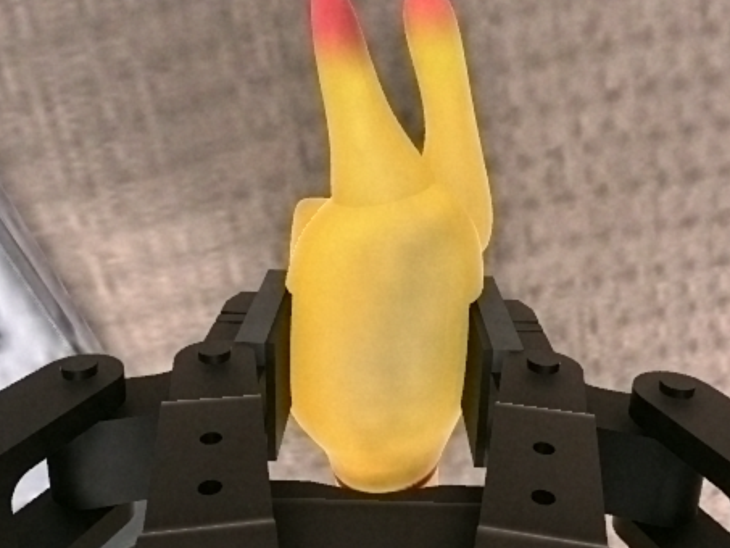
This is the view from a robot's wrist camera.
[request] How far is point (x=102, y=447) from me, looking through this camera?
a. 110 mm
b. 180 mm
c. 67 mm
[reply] a. 110 mm
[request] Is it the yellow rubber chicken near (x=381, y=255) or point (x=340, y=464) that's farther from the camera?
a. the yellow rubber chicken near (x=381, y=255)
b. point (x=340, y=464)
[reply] b. point (x=340, y=464)
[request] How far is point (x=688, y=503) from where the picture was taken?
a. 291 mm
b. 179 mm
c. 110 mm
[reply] c. 110 mm
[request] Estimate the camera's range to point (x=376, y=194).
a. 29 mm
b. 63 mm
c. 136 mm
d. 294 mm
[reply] c. 136 mm
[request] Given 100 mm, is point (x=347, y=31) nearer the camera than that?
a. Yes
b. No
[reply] b. No
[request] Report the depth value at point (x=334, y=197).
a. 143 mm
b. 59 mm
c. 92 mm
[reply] a. 143 mm
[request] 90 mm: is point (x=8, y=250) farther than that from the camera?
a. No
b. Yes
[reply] b. Yes
